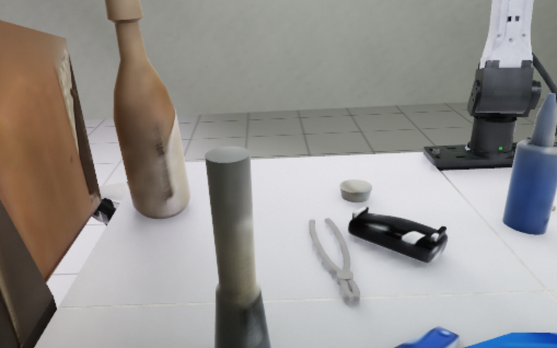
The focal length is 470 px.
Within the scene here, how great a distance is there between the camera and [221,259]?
1.080 ft

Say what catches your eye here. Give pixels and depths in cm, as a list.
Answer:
- bottle (140, 127): 58.9 cm
- blue cylinder (528, 173): 56.5 cm
- grey torch (239, 299): 33.8 cm
- grey pliers (344, 280): 49.4 cm
- shallow cup (350, 189): 67.7 cm

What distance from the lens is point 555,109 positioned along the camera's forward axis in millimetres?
539

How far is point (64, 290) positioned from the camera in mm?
1731

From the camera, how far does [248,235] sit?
324 millimetres

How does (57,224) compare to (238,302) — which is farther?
(57,224)

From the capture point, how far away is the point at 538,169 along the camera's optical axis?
0.555 metres

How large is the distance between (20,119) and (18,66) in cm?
6.0

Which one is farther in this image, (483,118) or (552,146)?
(483,118)

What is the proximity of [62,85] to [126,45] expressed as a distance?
0.119m

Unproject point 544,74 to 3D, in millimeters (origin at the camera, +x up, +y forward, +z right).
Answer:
(158, 778, 425)

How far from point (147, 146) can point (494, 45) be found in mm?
518

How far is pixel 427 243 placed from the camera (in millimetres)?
521

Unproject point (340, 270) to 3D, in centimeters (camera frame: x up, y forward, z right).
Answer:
(-10.5, 50.7, 6.7)

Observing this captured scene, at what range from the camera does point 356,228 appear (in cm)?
57.5

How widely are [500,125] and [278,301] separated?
48.2 cm

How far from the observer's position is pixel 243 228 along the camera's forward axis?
31.8 cm

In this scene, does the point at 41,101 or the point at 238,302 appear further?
the point at 41,101
